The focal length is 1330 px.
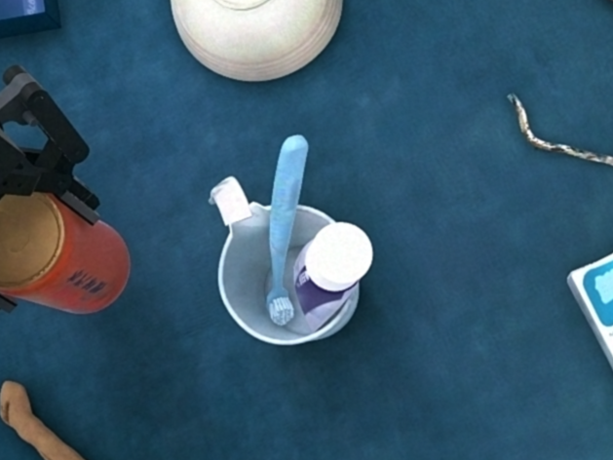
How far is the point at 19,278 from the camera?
68.7cm

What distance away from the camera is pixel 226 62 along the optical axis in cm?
87.2

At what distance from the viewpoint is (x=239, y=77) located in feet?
2.91

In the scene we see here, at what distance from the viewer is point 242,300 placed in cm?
80.3

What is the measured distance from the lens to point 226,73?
888 mm

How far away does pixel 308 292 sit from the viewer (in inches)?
29.58

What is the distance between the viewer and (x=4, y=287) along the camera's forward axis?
683 mm

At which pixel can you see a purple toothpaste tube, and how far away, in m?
(317, 304), 0.759 m

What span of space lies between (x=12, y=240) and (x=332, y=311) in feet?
0.63

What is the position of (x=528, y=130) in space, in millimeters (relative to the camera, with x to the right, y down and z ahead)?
(143, -64, 859)

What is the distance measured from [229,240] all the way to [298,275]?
4.6 cm

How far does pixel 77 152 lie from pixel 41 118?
1.36 inches

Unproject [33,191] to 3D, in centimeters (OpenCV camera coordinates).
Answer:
(-13.8, -2.0, 67.6)

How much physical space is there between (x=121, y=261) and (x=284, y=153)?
138 mm

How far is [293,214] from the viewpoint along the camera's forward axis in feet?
2.51

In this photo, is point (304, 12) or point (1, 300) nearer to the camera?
point (1, 300)

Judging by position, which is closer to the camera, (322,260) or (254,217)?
(322,260)

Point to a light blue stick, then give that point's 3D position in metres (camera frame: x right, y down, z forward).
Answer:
(288,152), at (-0.009, -0.041, 0.711)

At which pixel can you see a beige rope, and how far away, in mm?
(526,133), 859 mm

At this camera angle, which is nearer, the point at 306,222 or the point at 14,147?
the point at 14,147
